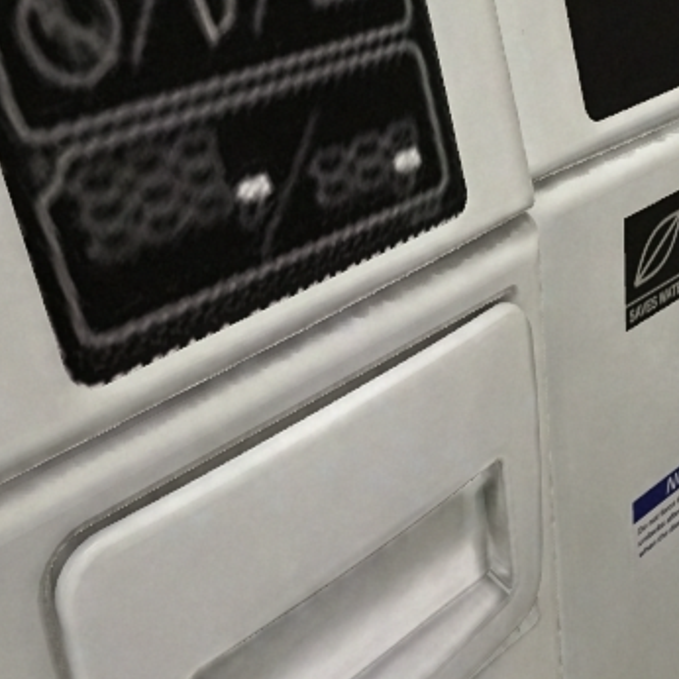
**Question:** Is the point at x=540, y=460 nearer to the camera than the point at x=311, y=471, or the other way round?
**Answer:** The point at x=311, y=471.

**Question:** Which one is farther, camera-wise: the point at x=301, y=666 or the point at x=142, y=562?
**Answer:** The point at x=301, y=666.

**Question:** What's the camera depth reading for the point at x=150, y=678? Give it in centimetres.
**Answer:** 23.1 centimetres.

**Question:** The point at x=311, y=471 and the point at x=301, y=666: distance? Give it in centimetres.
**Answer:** 5.4 centimetres.

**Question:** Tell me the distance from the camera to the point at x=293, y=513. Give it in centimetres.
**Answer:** 24.7 centimetres.

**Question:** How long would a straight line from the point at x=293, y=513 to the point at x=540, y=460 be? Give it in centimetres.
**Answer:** 9.3 centimetres.

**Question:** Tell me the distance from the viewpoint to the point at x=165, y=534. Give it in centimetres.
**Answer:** 22.6 centimetres.

